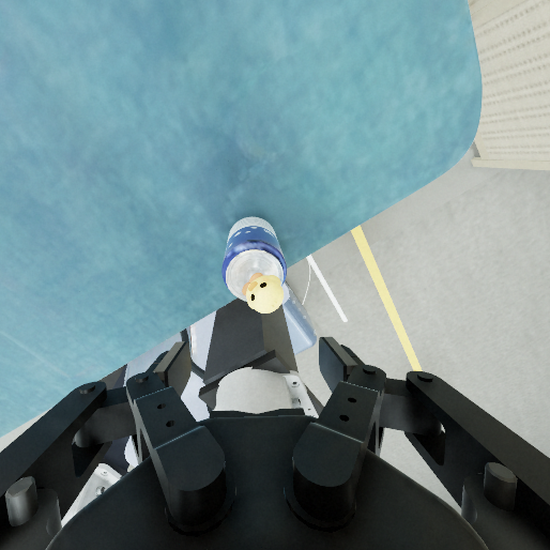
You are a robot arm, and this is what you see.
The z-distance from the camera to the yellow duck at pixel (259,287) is eight inches.
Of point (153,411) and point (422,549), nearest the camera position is point (422,549).
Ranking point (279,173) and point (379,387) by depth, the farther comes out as point (279,173).
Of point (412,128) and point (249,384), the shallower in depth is point (412,128).
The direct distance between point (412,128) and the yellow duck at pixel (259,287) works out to ten inches.
